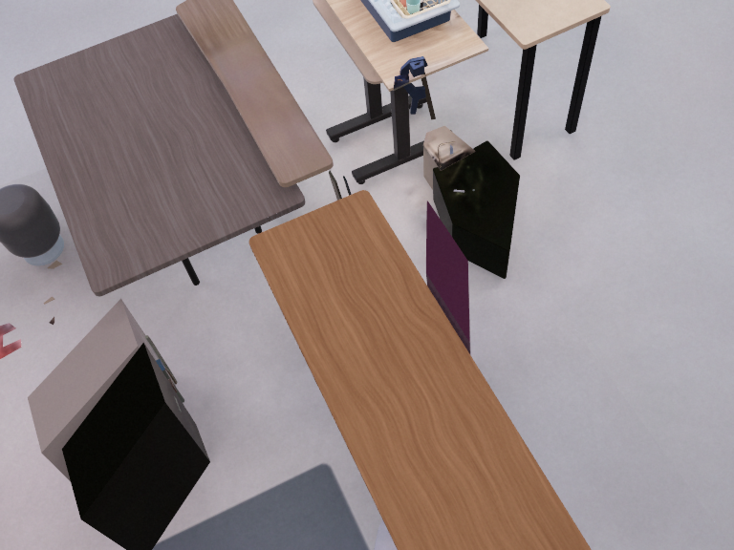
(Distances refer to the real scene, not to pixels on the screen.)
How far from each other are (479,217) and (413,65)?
0.652 metres

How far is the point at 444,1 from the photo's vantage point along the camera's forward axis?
108.62 inches

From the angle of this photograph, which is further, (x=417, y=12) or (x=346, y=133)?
(x=346, y=133)

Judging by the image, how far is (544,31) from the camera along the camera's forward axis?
9.160 ft

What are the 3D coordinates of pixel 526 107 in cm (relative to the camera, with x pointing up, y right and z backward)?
(66.4, 63.0, -308.9)

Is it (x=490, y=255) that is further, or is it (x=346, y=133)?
(x=346, y=133)

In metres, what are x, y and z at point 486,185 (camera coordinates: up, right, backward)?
(0.347, 0.466, -3.031)

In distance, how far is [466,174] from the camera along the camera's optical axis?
3069 mm

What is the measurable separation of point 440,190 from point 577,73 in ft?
2.434

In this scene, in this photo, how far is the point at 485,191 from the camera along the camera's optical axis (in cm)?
301.6

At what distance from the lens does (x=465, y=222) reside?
2.946m

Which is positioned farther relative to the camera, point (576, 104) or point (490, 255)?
point (576, 104)

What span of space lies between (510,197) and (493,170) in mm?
146

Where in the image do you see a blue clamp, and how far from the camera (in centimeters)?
[417, 64], 260.7 centimeters

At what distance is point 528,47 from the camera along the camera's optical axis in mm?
2779

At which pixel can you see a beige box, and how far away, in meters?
(442, 140), 3.165 meters

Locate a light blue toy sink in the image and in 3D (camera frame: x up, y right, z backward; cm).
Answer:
[384,19], at (89.1, 6.2, -272.1)

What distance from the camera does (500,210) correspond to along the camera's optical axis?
9.718ft

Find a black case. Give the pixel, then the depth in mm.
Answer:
(468, 189), 3027 mm

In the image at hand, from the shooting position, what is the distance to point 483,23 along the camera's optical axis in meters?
3.686

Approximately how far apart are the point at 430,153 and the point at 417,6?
24.60 inches
